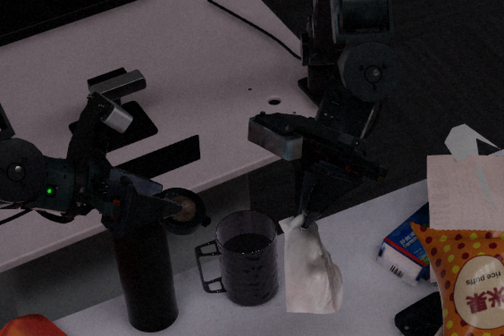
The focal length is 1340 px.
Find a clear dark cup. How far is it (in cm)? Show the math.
Pixel: (247, 256)
Edges: (234, 212), (240, 305)
Size in pixels = √((240 − 234)² + (305 − 212)²) = 93 px
Real size ≈ 12.0 cm
Depth = focal length × real size / size in pixels = 1340 × 12.0 / 93 = 172.9 cm
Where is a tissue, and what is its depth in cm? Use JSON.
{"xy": [302, 283], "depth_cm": 148.8}
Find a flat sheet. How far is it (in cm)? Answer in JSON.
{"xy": [479, 181], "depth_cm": 177.6}
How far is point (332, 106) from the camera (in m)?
1.453
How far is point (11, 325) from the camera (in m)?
1.677
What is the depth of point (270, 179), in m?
3.014
